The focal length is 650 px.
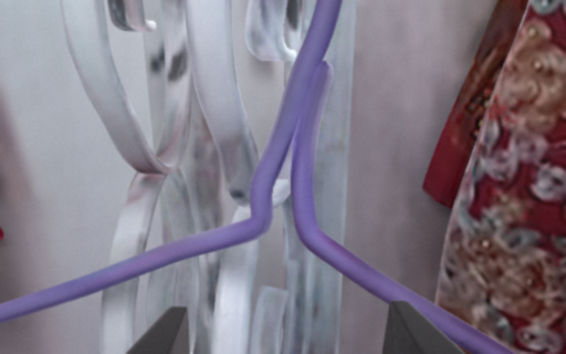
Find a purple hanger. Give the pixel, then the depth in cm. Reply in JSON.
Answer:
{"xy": [303, 103], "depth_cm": 13.9}

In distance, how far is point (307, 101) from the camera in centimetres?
13.9

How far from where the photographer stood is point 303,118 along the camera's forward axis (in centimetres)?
14.0

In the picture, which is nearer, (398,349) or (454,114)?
(398,349)

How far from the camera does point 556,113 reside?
31.8 centimetres

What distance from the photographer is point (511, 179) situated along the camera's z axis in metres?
0.343

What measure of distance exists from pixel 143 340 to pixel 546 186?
0.949 ft

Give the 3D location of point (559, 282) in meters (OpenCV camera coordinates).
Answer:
(0.152, 0.058, 0.355)

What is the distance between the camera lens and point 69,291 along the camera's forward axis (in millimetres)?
169

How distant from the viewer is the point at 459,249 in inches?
14.94

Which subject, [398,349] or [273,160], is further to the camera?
[273,160]

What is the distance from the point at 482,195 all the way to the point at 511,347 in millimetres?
97

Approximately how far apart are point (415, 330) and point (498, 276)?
0.295 metres

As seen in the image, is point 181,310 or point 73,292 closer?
point 181,310

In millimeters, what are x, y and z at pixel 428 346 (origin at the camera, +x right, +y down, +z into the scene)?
(20, 23, 88)

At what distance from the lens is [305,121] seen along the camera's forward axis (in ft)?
0.458

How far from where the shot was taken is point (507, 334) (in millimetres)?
378
